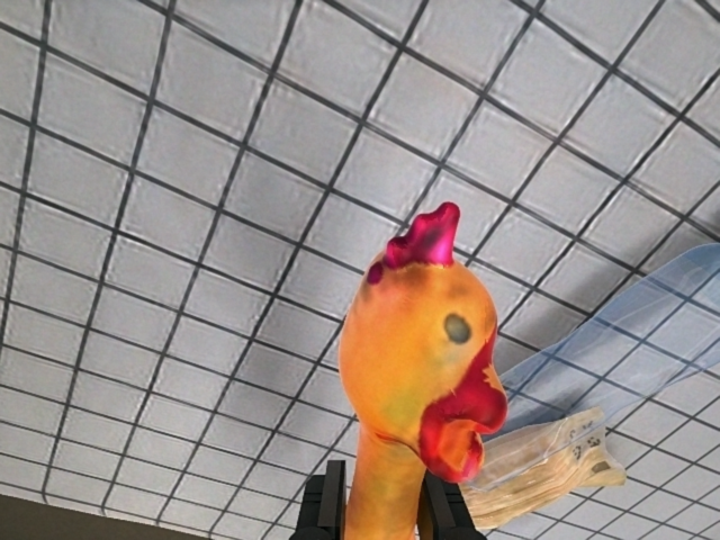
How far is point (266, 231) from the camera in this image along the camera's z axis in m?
0.234

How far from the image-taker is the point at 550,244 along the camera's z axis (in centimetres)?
24.3

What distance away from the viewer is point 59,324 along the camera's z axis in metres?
0.261

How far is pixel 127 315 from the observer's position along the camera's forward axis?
25.9 centimetres

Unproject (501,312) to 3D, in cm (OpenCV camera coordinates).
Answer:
(9.1, 2.7, 26.6)

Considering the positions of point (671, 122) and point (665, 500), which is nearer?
point (671, 122)

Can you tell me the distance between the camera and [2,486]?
33.8cm

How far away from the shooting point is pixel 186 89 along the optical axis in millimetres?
196

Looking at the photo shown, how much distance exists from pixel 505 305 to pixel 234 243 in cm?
17.1

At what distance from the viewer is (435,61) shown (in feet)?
0.635

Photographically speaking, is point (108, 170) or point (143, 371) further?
point (143, 371)

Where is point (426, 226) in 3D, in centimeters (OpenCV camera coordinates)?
(1.6, -1.0, 9.7)

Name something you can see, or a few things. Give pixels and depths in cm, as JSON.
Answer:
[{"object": "orange rubber chicken", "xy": [413, 394], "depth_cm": 10.1}]

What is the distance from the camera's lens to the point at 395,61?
0.633 ft

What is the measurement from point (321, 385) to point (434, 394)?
0.208m

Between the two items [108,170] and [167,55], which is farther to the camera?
[108,170]

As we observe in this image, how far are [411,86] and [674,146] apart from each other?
0.469 ft
